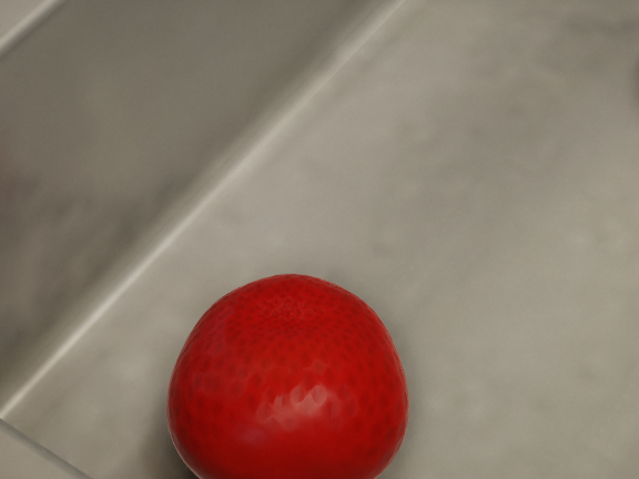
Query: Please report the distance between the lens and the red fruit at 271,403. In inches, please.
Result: 9.4
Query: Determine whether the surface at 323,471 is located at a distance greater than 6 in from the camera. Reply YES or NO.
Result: YES.
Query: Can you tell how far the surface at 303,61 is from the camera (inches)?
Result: 12.6
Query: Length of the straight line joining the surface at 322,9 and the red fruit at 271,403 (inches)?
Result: 4.4
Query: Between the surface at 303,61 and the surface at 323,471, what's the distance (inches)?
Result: 4.4
